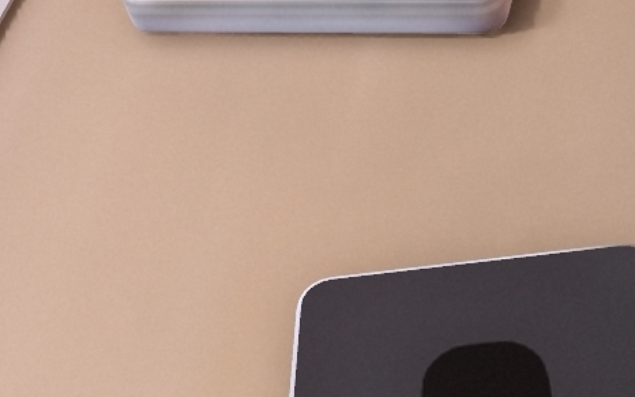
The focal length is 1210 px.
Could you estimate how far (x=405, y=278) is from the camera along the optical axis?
0.644 feet

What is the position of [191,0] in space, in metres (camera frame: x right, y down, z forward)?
(-0.028, -0.044, 0.277)

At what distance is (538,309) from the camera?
186mm

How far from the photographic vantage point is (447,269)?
19.5cm

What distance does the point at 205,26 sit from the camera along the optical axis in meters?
0.281

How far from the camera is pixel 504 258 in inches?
7.64

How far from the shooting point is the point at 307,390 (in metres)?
0.186

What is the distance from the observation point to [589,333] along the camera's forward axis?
0.180m

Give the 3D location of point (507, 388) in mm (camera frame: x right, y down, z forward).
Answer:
(28, 28, 177)

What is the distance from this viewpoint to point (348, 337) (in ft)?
0.626

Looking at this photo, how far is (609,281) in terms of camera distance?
186 millimetres
